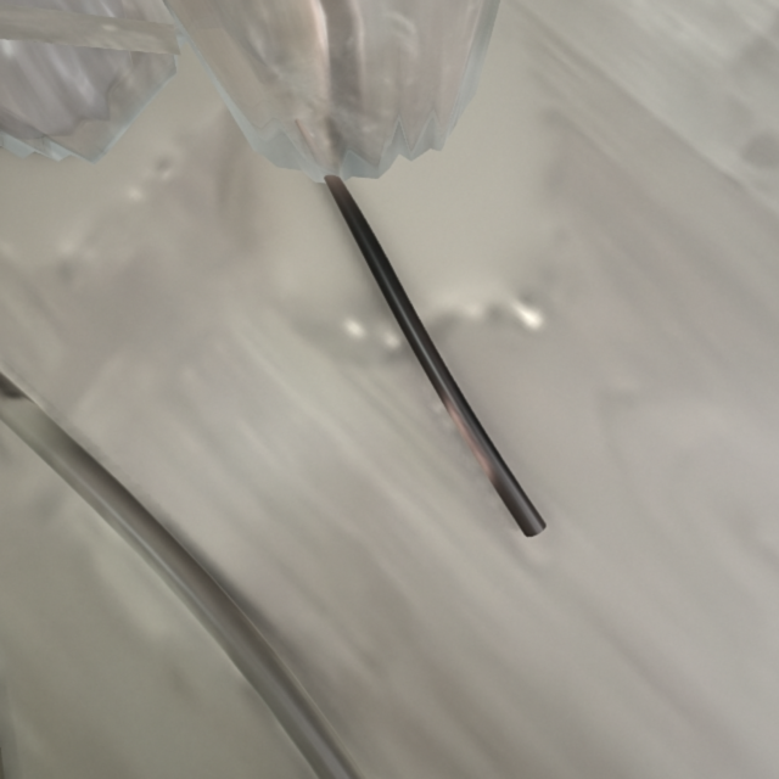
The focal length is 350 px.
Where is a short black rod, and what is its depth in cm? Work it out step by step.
Pixel: (534, 527)
Opposite edges: (324, 176), (536, 535)
Span in pixels = √((536 - 324)² + (535 - 176)²) = 417 px
Physical span ≈ 16.8 cm
Distance = focal length · physical span / span in pixels = 350 · 16.8 / 417 = 14.1 cm
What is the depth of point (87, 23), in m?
0.103
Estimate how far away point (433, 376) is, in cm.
13.7
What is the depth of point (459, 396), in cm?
13.6
